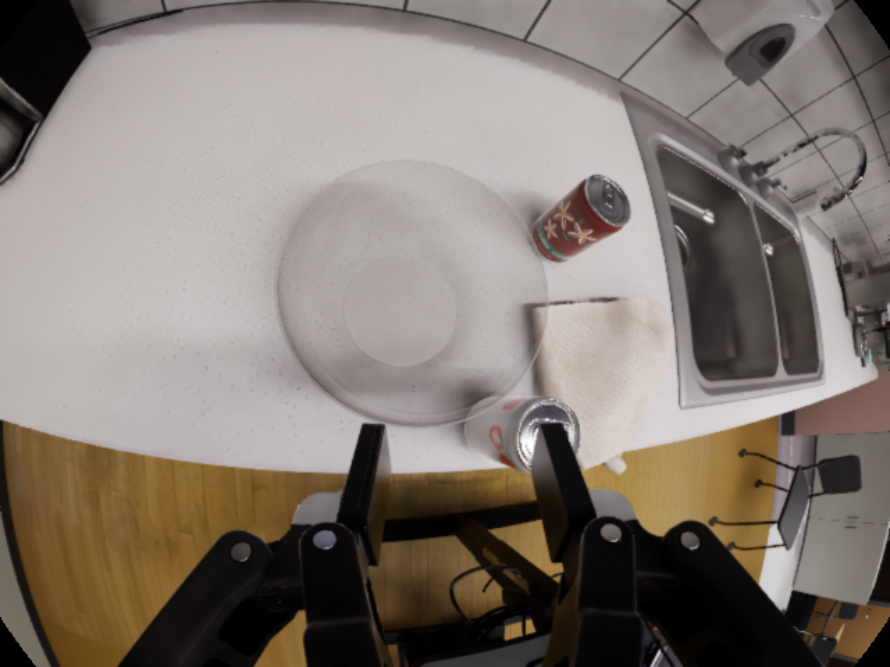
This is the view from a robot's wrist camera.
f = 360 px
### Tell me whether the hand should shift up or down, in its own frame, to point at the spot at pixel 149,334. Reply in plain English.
In the gripper's frame, the vertical direction toward the spot at pixel 149,334 is down.

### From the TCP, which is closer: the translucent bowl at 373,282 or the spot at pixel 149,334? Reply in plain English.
If you compare the translucent bowl at 373,282 and the spot at pixel 149,334, the one nearest the gripper jaws is the translucent bowl at 373,282.

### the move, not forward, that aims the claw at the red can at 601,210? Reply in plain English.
For a straight-on approach to the red can at 601,210, shift the end effector 0.132 meters to the right and 0.051 meters up.

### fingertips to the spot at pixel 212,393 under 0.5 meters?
yes

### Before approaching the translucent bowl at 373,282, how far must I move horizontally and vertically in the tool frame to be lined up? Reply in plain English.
To center the translucent bowl at 373,282 on the tool axis, the gripper moves 0.070 meters to the left and 0.021 meters down.

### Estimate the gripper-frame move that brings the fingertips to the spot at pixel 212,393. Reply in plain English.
Using the gripper's own axes, the move from the fingertips to the spot at pixel 212,393 is 0.207 meters to the left, 0.085 meters down and 0.133 meters forward.

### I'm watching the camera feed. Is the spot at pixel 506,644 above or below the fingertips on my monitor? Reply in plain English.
In the image, the spot at pixel 506,644 is below the fingertips.

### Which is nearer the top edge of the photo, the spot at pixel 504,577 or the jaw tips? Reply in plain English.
The jaw tips are closer to the top edge than the spot at pixel 504,577.

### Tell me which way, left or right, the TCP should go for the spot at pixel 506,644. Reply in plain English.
Relative to the end effector, the spot at pixel 506,644 falls on the right.

